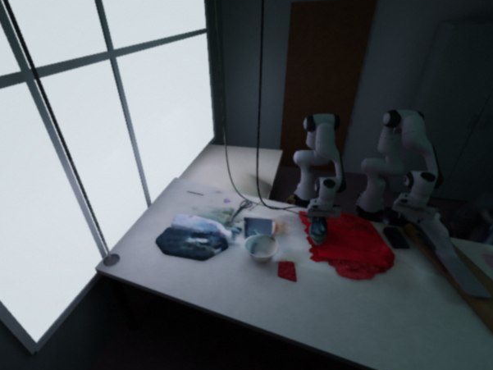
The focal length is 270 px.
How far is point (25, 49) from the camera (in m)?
1.047
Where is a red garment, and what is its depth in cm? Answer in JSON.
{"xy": [345, 233], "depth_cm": 182.8}
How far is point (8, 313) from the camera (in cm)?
126.5
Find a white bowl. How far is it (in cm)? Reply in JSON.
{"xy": [258, 243], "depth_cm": 172.9}
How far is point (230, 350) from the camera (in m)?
1.967
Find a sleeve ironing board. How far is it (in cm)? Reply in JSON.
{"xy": [442, 235], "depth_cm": 162.8}
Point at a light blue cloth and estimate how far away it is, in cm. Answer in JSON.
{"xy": [193, 224], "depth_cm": 194.3}
